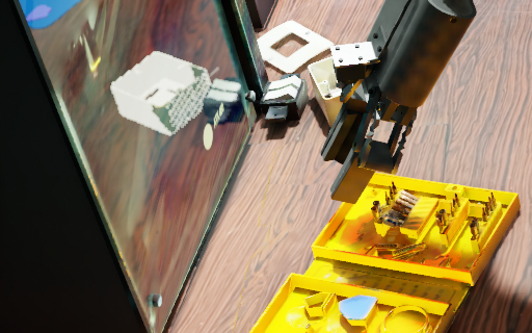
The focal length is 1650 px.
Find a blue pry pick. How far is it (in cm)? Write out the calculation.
Pixel: (355, 310)
Endpoints: (338, 307), (373, 307)
Span in pixels = 373 − 338 = 35 px
Real span ≈ 2.9 cm
Distance = focal length × real span ÷ span in pixels = 1650 × 2.9 ÷ 35 = 136.7 cm
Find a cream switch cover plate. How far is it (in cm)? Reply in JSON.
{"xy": [273, 56], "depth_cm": 167.8}
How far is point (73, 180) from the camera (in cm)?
128.2
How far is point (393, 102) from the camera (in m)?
1.31
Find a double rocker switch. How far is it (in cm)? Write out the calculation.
Pixel: (284, 98)
Endpoints: (261, 98), (308, 98)
Span in pixels = 308 − 261 = 47 px
Real span ≈ 4.8 cm
Distance = focal length × real span ÷ span in pixels = 1650 × 4.8 ÷ 47 = 168.5 cm
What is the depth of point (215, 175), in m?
1.51
